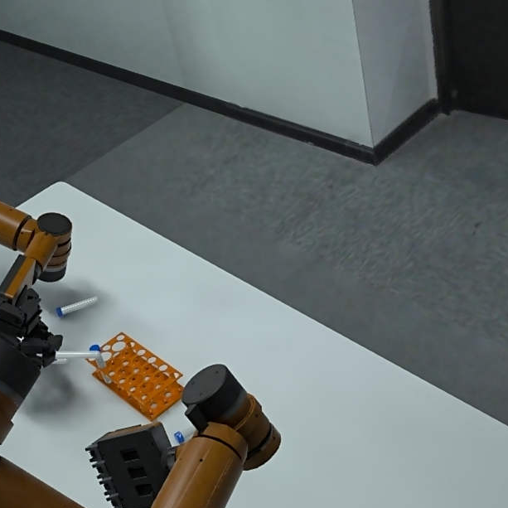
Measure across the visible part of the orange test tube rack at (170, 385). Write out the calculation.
Actual size ≈ 11.2 cm
Edge pixels: (119, 396), (153, 353)
Size in the image = √((153 - 119)² + (396 - 353)²) = 55 px
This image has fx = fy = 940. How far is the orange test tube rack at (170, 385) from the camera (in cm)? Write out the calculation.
Depth = focal length · actual size / size in the image = 940 · 11.2 / 55 = 191.4 cm
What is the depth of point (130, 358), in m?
1.902
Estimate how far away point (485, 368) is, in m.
2.724
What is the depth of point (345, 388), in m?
1.777
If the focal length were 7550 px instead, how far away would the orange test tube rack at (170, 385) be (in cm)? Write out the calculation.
Depth = focal length · actual size / size in the image = 7550 · 11.2 / 55 = 1537.5 cm
